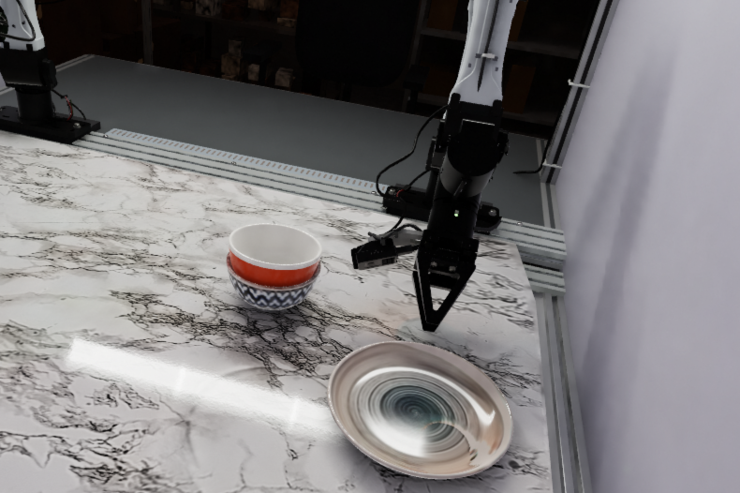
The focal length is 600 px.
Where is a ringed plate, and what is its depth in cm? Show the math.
Location: (385, 404)
Opposite edges: (328, 379), (511, 440)
Span in pixels = √((511 − 328)² + (440 − 379)²) = 193 px
Physical span ≈ 19.4 cm
Distance from the camera = focal length × physical span ÷ span in pixels = 600 × 19.4 ÷ 193 = 60.3 cm
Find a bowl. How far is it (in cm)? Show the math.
Location: (265, 259)
Opposite edges: (229, 254), (321, 254)
Span in pixels = 321 − 229 = 92 px
Physical span ≈ 11.1 cm
Distance from the camera = focal length × physical span ÷ span in pixels = 600 × 11.1 ÷ 92 = 72.4 cm
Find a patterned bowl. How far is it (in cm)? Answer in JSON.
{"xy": [264, 301], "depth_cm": 72.9}
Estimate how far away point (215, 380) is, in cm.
65.8
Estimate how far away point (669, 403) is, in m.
0.509
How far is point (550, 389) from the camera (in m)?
0.774
